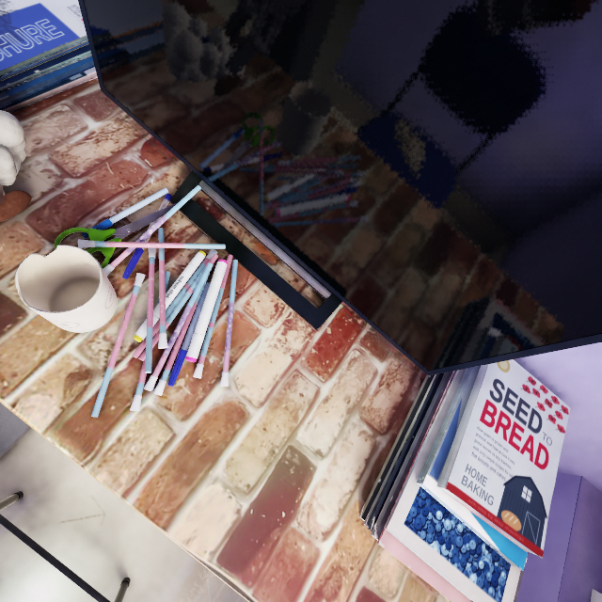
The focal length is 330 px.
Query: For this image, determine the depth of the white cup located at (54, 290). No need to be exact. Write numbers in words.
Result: forty centimetres
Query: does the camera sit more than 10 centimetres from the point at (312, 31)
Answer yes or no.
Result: yes
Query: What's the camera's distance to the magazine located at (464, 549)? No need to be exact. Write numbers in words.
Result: forty-one centimetres
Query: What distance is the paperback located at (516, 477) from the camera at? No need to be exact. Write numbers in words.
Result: forty-three centimetres
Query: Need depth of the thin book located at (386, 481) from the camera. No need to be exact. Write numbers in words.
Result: forty-five centimetres
